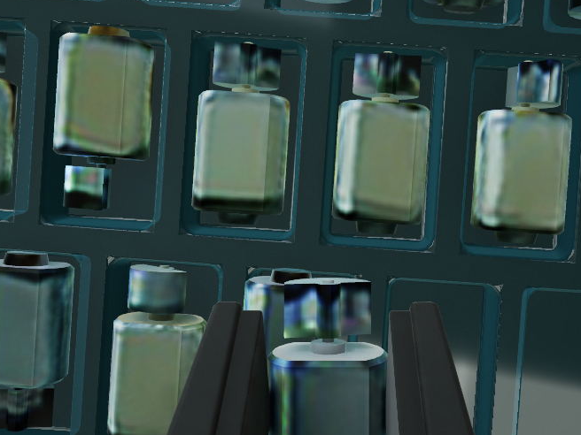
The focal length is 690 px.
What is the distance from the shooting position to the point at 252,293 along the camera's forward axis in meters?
0.146

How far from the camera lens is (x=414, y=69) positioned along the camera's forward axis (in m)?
0.147

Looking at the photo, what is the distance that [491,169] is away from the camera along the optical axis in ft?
0.462

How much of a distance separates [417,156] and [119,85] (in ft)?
0.210

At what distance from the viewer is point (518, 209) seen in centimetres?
13.9

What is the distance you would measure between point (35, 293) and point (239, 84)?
2.44 inches

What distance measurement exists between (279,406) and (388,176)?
56 millimetres

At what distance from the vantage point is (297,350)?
0.374 feet

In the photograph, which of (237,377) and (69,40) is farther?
(69,40)

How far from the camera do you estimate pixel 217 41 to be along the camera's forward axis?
0.150m

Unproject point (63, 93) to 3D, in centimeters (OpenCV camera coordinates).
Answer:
(-4.7, -2.6, 14.7)

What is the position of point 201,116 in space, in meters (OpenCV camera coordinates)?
(-0.019, -0.021, 0.147)

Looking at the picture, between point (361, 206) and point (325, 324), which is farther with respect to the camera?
point (361, 206)

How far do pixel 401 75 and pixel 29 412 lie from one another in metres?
0.112

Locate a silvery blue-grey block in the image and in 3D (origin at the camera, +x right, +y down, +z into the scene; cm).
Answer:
(24, 309), at (-5.6, 1.9, 15.0)

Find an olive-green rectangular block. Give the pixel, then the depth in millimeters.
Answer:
[91, 117], 147 millimeters

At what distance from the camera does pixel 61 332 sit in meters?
0.155

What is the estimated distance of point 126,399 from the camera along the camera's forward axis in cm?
14.8

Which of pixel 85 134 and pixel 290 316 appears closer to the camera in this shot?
pixel 290 316
